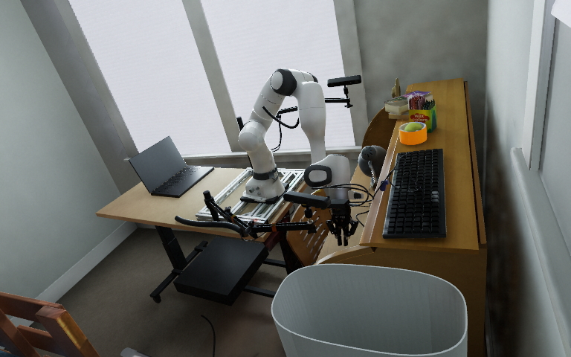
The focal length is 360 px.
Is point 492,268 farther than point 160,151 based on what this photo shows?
No

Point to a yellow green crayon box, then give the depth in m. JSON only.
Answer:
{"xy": [417, 116], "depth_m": 1.289}

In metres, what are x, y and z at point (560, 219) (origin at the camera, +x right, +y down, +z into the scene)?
(0.423, 0.062, 0.551)

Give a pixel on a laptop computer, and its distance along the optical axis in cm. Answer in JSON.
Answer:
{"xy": [166, 158], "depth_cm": 237.1}

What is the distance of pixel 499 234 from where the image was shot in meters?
1.299

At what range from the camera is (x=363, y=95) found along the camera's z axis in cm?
204.2

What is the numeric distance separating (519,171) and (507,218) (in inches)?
19.06

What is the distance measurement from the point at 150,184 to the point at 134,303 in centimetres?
96.8

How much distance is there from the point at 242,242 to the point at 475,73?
176.3 cm

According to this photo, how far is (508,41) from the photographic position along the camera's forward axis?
3.396 feet

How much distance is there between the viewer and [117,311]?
256.5 cm

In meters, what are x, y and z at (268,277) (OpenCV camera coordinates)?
(-0.122, 0.690, 2.516)

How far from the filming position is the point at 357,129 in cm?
216.4

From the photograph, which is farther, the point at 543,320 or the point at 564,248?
the point at 543,320

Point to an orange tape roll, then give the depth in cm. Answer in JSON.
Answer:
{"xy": [404, 138], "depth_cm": 124.7}

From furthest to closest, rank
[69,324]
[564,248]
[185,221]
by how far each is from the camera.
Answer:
[185,221], [69,324], [564,248]

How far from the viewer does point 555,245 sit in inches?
20.77

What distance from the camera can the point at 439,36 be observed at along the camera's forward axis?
5.811 feet

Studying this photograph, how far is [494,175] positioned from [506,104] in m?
0.465

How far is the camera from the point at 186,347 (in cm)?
214.5
